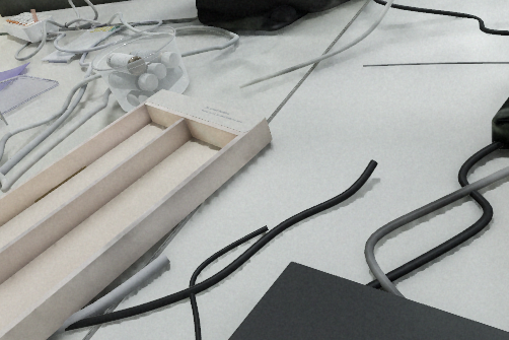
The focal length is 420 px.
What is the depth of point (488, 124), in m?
0.334
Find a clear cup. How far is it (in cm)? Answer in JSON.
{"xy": [171, 68], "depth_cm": 52.7}
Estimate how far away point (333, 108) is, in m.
0.420
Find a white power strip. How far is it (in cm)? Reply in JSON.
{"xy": [23, 29], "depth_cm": 102.3}
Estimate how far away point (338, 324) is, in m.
0.193
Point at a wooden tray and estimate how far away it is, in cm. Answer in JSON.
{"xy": [91, 228], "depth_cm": 37.0}
